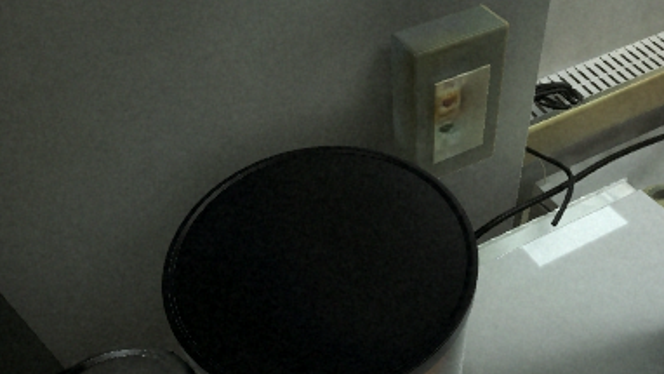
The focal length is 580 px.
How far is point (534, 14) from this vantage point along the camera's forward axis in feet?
1.44

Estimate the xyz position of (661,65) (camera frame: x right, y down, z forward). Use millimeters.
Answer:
(378, -139, 646)

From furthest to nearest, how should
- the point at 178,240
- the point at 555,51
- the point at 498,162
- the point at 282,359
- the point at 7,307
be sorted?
the point at 555,51
the point at 498,162
the point at 7,307
the point at 178,240
the point at 282,359

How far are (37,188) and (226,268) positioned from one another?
0.14m

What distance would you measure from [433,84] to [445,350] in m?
0.19

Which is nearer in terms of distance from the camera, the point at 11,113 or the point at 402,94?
the point at 11,113

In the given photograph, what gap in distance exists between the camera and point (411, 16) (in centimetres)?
39.0

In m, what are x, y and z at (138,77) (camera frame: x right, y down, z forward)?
(-0.110, -0.062, 0.338)

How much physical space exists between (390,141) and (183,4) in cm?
19.8

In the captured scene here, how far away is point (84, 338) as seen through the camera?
1.486ft

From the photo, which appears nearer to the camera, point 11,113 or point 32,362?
point 11,113

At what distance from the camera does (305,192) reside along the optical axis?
33.7 cm

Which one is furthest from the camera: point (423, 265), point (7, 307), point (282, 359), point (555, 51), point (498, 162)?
point (555, 51)

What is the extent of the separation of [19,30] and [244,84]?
4.86 inches

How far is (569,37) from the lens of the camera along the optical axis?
634mm

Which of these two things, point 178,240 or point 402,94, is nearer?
point 178,240

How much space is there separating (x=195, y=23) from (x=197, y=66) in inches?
1.08

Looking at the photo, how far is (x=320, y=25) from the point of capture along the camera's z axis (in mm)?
365

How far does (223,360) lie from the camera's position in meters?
0.27

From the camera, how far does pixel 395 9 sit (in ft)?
1.25

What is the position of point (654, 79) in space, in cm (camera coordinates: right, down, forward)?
(36.5, -12.2, 64.0)

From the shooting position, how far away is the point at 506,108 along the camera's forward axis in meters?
0.49

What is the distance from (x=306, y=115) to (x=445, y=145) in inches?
4.16
